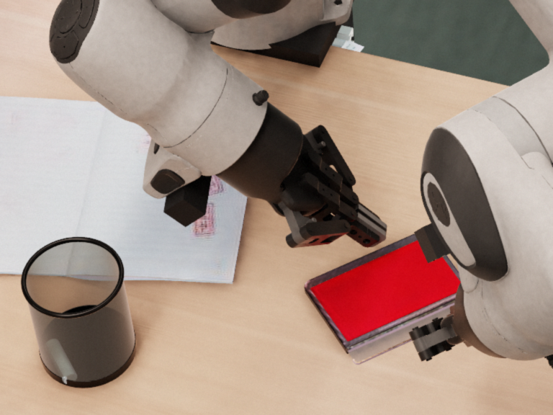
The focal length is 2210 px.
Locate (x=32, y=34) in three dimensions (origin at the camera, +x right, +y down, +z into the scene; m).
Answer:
(-0.239, -0.170, 2.164)

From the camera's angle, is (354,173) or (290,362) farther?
(354,173)

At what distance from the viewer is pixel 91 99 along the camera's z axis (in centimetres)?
210.0

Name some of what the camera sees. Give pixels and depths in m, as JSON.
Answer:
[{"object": "black pen holder", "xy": [74, 315], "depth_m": 1.799}]

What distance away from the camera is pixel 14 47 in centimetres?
215.3

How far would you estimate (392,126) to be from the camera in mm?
2048

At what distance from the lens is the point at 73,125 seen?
2074mm

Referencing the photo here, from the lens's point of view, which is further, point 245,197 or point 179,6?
point 245,197

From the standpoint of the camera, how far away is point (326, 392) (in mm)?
1854

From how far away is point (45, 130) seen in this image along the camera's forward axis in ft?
6.796

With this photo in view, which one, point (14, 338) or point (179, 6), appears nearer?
point (179, 6)

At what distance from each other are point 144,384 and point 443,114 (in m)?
0.399

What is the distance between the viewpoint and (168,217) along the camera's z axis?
198.7 cm

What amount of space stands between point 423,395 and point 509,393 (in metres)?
0.072

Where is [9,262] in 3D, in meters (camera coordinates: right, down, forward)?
(-0.238, 0.049, 1.967)

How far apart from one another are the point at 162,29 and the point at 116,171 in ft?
0.996

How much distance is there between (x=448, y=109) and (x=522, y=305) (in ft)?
1.968

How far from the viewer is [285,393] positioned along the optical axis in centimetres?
185.6
